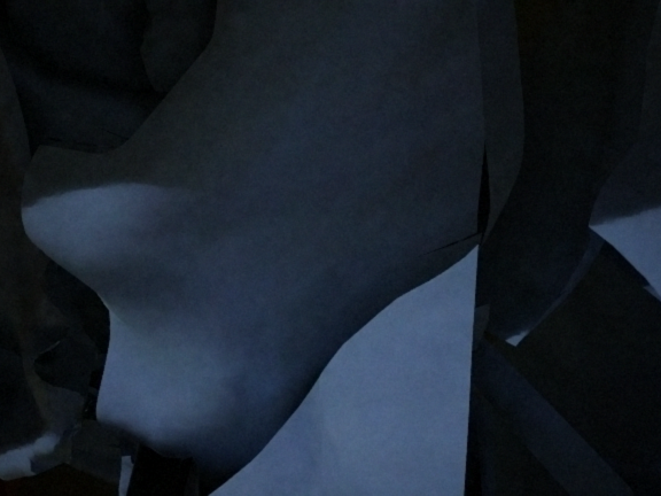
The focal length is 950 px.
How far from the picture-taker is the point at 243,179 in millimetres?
116

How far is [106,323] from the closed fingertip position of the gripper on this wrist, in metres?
0.059

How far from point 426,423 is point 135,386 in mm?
42

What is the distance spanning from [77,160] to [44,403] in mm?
69

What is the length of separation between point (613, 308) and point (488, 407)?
0.190ft

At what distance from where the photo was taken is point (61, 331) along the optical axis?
0.164 m

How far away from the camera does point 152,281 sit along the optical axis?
112 mm

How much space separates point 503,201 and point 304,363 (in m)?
0.042

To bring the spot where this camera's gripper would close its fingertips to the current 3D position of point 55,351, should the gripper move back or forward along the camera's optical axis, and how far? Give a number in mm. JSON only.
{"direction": "forward", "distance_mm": 51}

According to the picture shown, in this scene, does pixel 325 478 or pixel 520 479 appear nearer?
pixel 325 478

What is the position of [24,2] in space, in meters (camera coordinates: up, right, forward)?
(0.040, -0.050, 0.156)

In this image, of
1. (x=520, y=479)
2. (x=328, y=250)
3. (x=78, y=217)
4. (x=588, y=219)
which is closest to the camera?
(x=78, y=217)

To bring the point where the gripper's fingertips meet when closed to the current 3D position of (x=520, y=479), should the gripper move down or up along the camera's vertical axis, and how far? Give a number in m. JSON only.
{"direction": "down", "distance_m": 0.029}

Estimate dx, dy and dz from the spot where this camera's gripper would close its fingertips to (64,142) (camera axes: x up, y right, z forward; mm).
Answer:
(47, -40, 9)

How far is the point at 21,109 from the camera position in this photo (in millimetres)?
160

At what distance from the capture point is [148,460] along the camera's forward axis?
0.130 m

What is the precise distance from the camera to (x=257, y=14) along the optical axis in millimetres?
119

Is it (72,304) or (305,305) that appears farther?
(72,304)

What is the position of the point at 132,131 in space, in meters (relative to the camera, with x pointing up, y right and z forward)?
(0.020, -0.034, 0.161)

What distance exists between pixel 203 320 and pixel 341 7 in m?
0.045

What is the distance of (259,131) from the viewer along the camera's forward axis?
0.385 feet

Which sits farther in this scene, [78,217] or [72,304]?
[72,304]

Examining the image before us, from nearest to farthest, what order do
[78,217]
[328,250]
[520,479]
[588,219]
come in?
[78,217] < [328,250] < [588,219] < [520,479]

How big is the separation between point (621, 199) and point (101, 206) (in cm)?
6.6

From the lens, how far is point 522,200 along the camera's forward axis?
0.553ft

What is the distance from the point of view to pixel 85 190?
0.108 meters

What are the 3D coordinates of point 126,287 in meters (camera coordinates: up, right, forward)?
(-0.005, -0.024, 0.112)
